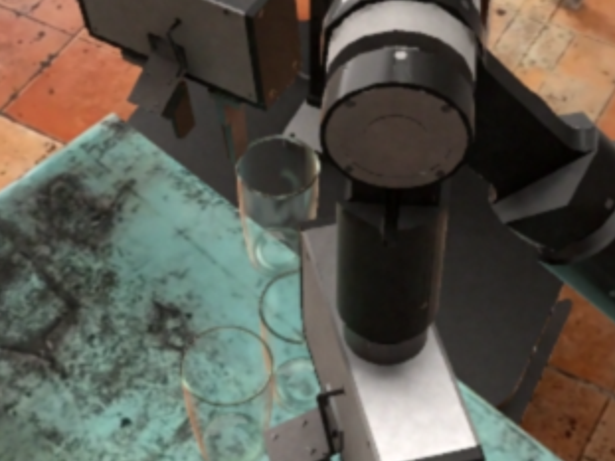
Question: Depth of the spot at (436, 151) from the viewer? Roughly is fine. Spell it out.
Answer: Forty-eight centimetres

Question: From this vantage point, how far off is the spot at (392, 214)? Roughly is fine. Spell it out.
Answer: Fifty-two centimetres

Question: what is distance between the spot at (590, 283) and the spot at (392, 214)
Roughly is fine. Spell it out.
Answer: Ten centimetres

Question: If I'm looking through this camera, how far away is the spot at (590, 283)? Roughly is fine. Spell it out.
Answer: Fifty-six centimetres

